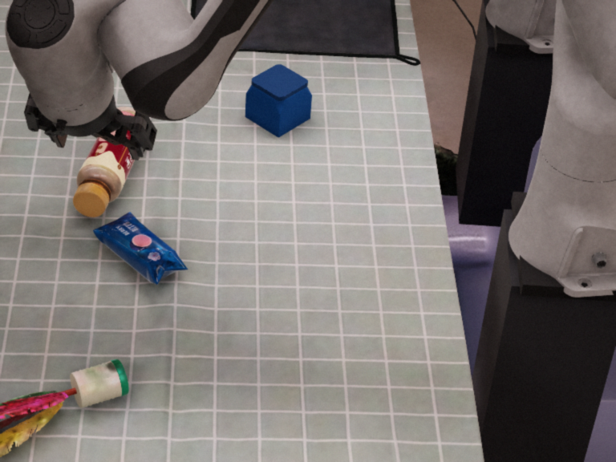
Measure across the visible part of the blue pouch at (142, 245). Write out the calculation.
Real size ≈ 4.6 cm
Endpoints: (128, 263), (153, 234)
Apparent size = √((153 − 128)² + (263 − 234)²) = 38 px
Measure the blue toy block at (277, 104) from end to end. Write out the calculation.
Real size ≈ 8.4 cm
Endpoints: (263, 128), (296, 73)
Apparent size = √((296 − 263)² + (128 − 73)²) = 64 px
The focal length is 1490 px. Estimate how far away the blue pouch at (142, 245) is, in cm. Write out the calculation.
Depth = focal length × real size ÷ apparent size = 1490 × 4.6 ÷ 38 = 180.4 cm
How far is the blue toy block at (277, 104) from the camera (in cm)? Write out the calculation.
Depth = focal length × real size ÷ apparent size = 1490 × 8.4 ÷ 64 = 195.6 cm
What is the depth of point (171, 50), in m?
1.458
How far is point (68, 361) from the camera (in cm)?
161.4
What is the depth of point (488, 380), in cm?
188.6
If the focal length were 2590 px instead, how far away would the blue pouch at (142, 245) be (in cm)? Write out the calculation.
Depth = focal length × real size ÷ apparent size = 2590 × 4.6 ÷ 38 = 313.5 cm
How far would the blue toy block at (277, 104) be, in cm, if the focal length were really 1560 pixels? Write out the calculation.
Depth = focal length × real size ÷ apparent size = 1560 × 8.4 ÷ 64 = 204.8 cm
